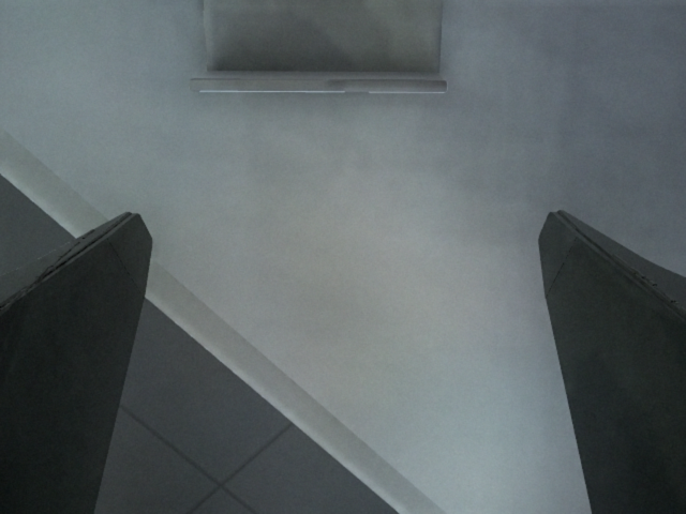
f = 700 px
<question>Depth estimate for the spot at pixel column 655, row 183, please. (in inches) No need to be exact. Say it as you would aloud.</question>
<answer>Eight inches.</answer>
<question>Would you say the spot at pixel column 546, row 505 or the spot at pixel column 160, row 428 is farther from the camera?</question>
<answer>The spot at pixel column 160, row 428.</answer>
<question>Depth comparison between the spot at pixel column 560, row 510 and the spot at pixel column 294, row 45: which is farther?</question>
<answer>The spot at pixel column 560, row 510.</answer>
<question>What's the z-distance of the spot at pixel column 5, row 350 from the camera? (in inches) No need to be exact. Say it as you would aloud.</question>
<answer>Four inches.</answer>
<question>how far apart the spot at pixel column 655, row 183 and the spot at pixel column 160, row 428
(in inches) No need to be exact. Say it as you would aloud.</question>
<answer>Sixty-seven inches.</answer>
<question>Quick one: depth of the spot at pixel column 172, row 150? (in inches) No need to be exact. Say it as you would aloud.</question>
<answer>Eight inches.</answer>
